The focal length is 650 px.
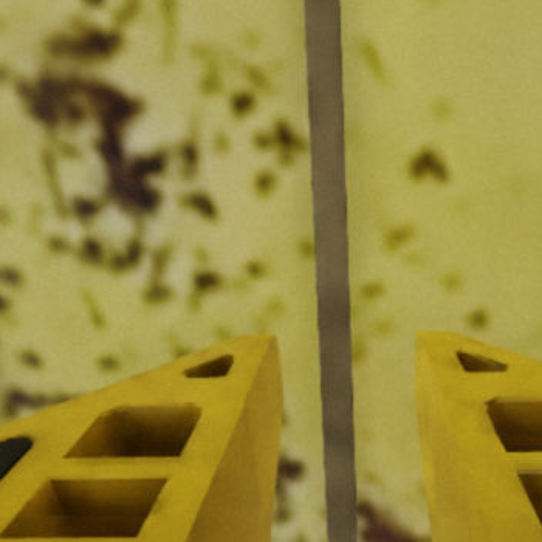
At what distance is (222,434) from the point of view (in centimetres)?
6.7

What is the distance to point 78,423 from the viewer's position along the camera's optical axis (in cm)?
7.2

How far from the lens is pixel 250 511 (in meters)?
0.08

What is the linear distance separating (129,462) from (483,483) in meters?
0.03

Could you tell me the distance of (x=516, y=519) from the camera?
0.169 feet

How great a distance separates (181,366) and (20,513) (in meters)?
0.03

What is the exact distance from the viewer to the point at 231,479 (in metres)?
0.07

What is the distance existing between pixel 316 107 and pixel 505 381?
0.194 ft

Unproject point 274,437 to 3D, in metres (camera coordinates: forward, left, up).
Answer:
(0.094, -0.001, -0.023)

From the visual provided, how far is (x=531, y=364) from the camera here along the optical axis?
0.249 feet

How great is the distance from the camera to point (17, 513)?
0.06m

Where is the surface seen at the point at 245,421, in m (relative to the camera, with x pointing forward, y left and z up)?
(0.074, 0.002, -0.016)

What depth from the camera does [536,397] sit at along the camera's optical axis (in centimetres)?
6.9

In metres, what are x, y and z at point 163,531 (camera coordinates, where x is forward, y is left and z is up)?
(0.054, 0.008, -0.020)

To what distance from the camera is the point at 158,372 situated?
82 mm
